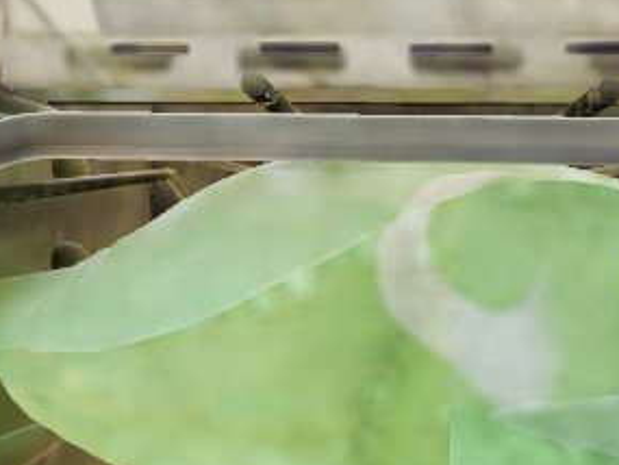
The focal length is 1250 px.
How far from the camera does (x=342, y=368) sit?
0.360 feet

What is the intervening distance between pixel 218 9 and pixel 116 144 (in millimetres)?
93

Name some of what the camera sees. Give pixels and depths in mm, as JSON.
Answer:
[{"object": "green snack pack", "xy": [350, 342], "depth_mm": 110}]

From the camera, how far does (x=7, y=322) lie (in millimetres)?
131

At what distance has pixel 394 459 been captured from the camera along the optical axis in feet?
0.35

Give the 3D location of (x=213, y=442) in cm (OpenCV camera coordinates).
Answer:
(-0.8, 1.8, 10.9)

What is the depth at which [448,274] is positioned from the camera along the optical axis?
4.27 inches

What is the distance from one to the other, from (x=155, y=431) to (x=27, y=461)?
0.07 metres

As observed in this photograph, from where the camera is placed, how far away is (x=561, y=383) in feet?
0.36

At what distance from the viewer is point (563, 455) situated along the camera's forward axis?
114 millimetres

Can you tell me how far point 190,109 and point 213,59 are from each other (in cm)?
11.5

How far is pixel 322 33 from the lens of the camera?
0.523 ft

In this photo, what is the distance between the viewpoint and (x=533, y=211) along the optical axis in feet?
0.37

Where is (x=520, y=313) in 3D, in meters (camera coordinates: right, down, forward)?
(0.019, 0.007, 0.111)
